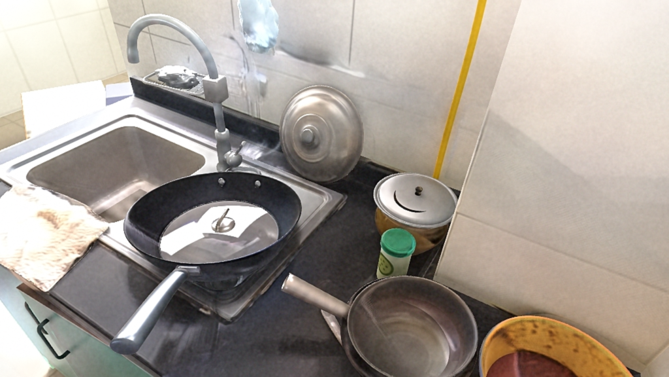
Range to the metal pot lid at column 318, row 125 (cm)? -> 91.3 centimetres
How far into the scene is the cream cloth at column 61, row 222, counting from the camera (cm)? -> 83.3 centimetres
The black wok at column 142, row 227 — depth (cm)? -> 80.3 centimetres
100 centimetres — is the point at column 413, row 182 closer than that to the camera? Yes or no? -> yes
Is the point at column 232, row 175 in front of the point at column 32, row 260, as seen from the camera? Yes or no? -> no
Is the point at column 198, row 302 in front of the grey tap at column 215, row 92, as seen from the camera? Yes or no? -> yes
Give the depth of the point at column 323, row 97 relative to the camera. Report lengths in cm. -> 92.3 centimetres
